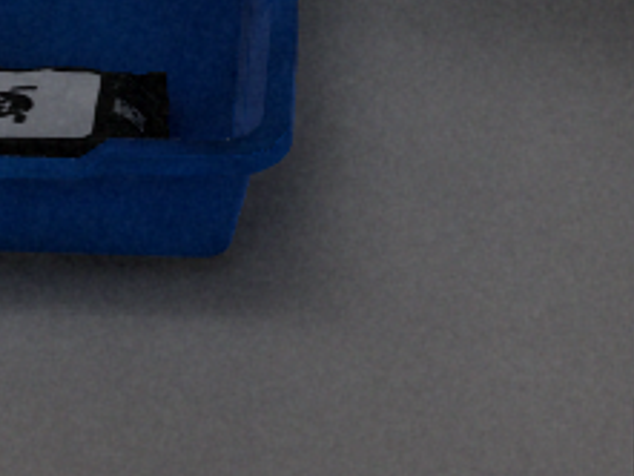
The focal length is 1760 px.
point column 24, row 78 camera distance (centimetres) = 80
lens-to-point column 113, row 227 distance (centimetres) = 74
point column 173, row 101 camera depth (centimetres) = 84
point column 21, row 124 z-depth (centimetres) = 77
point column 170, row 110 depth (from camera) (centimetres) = 83
